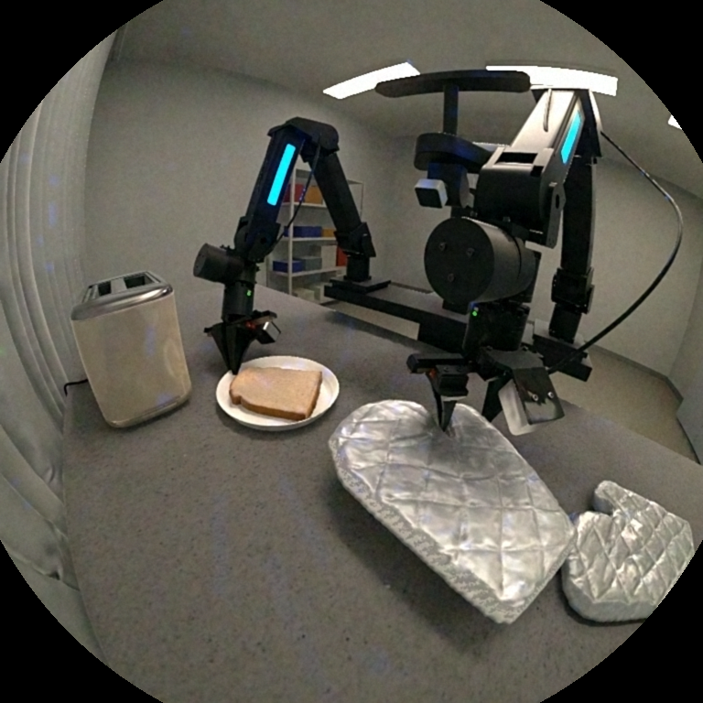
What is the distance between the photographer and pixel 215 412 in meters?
0.361

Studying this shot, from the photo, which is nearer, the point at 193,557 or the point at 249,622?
the point at 249,622

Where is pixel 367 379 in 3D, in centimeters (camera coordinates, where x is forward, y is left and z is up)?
(47.7, -2.8, -4.9)

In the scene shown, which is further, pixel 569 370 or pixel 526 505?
pixel 569 370

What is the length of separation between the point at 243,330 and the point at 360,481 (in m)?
0.319

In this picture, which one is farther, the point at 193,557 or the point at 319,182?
the point at 319,182

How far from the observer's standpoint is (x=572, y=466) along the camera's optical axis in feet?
0.926

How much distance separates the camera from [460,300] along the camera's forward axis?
174 millimetres

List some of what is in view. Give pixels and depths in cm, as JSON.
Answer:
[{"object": "silver oven mitt", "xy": [481, 533], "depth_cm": 15.9}, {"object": "bread slice", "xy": [260, 387], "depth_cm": 39.6}, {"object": "beige toaster", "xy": [140, 370], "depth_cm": 28.3}, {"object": "white plate", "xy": [329, 388], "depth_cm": 43.4}]

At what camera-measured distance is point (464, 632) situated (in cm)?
12.3

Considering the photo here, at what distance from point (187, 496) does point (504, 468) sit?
0.325m

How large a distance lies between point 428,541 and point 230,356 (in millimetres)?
385

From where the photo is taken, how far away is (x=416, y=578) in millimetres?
177

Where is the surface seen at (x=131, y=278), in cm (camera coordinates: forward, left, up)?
(37.6, 40.2, 13.3)

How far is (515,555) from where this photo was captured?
0.449ft

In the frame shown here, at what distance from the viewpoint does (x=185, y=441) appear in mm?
299

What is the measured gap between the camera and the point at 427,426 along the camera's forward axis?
27.4 centimetres

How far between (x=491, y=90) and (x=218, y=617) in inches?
29.38
